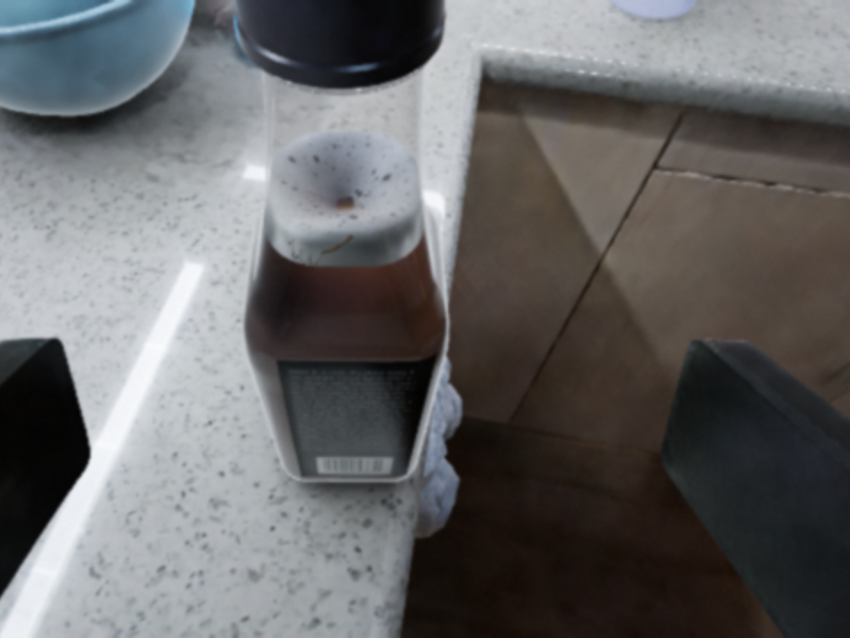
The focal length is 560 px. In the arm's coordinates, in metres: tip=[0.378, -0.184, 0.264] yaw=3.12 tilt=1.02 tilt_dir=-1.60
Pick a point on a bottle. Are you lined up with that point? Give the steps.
Bottle: pixel (335, 360)
Spot straight below the gripper: (361, 564)
Error right in the image: about -0.009 m
Error up in the image: about 0.035 m
Image right, in the arm's axes = (cos(yaw), sin(yaw)) = (cos(3.12), sin(3.12)) = (-1.000, 0.022)
Image up, in the arm's axes = (-sin(yaw), cos(yaw)) = (-0.022, -1.000)
Move = error right * image right + error up * image up = -0.009 * (-1.000, 0.022) + 0.035 * (-0.022, -1.000) = (0.008, -0.035) m
New position = tip + move = (0.378, -0.184) + (0.008, -0.035) = (0.386, -0.219) m
Distance to move = sqrt(0.008^2 + (-0.035)^2) = 0.036 m
Lined up (within 0.02 m)? 0.036 >= 0.02, so no
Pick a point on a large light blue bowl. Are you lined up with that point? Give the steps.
Large light blue bowl: pixel (22, 75)
Spot straight below the gripper: (361, 564)
Error right in the image: about -0.199 m
Error up in the image: about 0.252 m
Image right, in the arm's axes = (cos(yaw), sin(yaw)) = (cos(3.12), sin(3.12)) = (-1.000, 0.022)
Image up, in the arm's axes = (-sin(yaw), cos(yaw)) = (-0.022, -1.000)
Move = error right * image right + error up * image up = -0.199 * (-1.000, 0.022) + 0.252 * (-0.022, -1.000) = (0.193, -0.256) m
New position = tip + move = (0.378, -0.184) + (0.193, -0.256) = (0.571, -0.440) m
Distance to move = sqrt(0.193^2 + (-0.256)^2) = 0.321 m
Lined up (within 0.02 m)? 0.321 >= 0.02, so no
